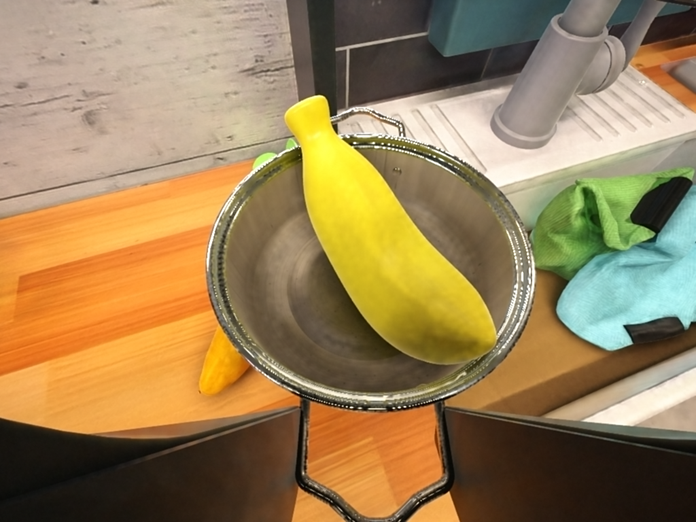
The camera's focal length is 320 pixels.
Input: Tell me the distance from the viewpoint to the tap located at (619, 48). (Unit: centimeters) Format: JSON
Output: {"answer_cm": 21.7}
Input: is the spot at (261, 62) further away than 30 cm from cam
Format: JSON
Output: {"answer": false}
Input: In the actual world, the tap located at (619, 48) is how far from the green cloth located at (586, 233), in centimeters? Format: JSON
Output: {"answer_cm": 12.8}
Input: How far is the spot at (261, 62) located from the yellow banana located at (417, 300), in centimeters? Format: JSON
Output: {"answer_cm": 18.0}
